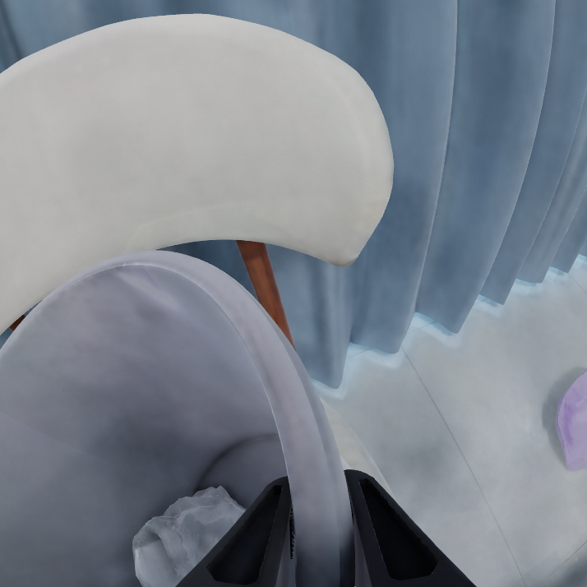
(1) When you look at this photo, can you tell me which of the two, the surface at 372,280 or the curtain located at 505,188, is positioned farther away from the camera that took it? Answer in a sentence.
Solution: The surface at 372,280 is more distant.
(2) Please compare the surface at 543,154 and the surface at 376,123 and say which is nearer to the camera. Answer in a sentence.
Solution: The surface at 376,123 sits closer.
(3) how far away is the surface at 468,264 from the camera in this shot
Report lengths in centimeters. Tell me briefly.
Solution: Roughly 66.8 cm.
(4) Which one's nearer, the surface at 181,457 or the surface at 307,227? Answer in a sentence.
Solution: That's the surface at 307,227.
